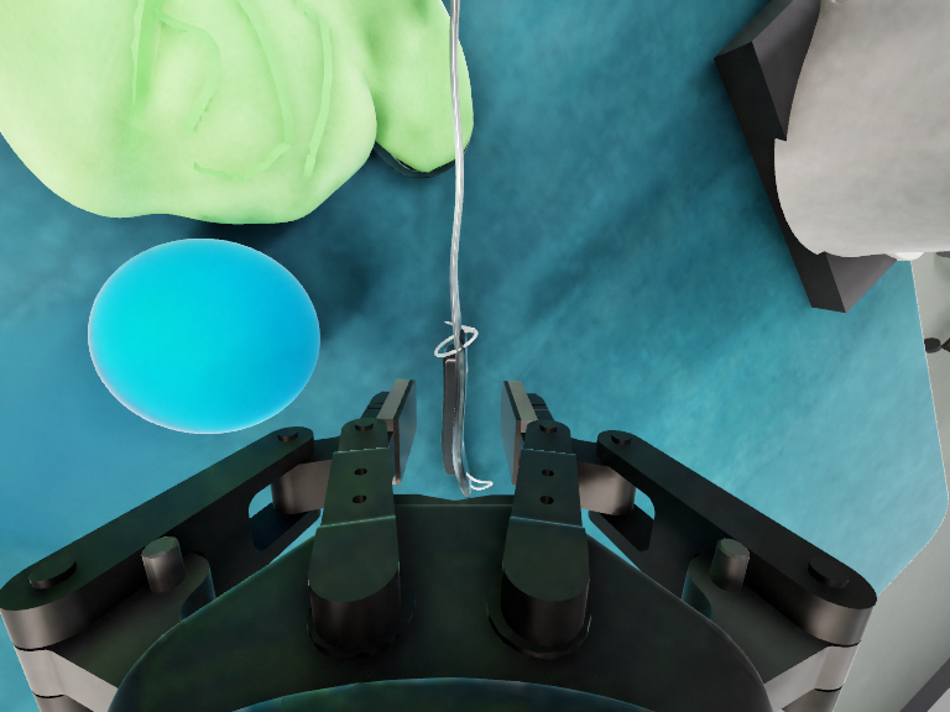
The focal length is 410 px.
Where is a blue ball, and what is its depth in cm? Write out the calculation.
Position in the image: (243, 340)
Opposite edges: (204, 238), (204, 433)
Size in the image = 433 − 238 = 195 px
True size ≈ 5.7 cm
Depth = focal length × true size / size in the image = 410 × 5.7 / 195 = 12.0 cm
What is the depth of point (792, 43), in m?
0.18
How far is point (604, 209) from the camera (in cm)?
20.3
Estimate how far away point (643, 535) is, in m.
0.10
